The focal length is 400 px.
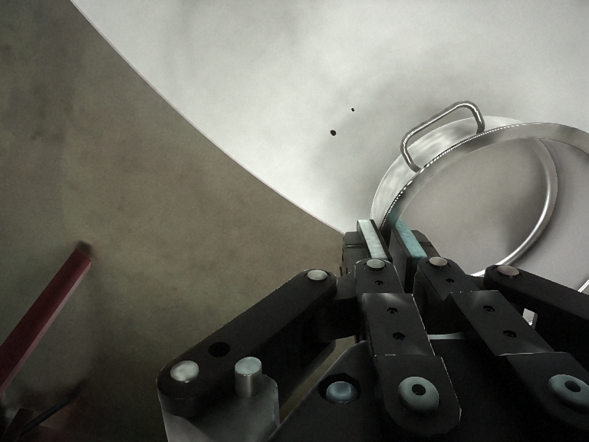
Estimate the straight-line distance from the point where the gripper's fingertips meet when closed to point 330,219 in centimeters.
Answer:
6.0

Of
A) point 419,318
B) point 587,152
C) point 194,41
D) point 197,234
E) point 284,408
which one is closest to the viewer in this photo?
point 419,318

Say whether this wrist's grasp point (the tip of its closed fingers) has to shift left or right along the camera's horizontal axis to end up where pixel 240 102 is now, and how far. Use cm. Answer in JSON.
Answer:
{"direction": "left", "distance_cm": 6.0}

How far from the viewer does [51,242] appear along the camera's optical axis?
3.372 ft

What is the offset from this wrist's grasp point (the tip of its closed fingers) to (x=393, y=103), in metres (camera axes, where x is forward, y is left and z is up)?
(0.029, -0.014, 0.066)

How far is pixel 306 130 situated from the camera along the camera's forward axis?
0.20m

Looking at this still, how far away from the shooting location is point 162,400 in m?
0.08

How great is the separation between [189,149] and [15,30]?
1.308 feet

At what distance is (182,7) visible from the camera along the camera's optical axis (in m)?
0.17

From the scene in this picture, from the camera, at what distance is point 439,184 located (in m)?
0.18

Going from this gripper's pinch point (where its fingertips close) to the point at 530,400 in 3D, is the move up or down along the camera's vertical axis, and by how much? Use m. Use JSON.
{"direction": "down", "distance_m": 0.022}

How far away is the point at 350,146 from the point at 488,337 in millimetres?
138

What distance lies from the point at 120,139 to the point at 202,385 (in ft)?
3.08

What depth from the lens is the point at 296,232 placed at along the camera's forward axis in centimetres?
105.3

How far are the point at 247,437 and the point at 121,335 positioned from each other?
4.092ft

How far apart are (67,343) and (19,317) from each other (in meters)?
0.15

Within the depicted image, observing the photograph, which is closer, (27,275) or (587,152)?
(587,152)

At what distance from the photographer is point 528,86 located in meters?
0.20

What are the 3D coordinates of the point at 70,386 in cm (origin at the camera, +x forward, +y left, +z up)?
(126.7, 70.2, -51.7)

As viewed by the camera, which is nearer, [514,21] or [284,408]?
[514,21]

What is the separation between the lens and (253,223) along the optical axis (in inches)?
40.69

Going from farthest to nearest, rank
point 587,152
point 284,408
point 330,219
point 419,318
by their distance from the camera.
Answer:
point 284,408
point 330,219
point 587,152
point 419,318

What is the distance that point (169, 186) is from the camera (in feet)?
3.20

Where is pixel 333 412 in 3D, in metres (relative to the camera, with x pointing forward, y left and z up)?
(0.076, -0.007, -0.036)

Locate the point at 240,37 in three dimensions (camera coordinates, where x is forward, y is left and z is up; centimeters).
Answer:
(18.1, 2.4, 8.2)

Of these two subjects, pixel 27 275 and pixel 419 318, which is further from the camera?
pixel 27 275

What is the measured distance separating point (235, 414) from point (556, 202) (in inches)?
7.01
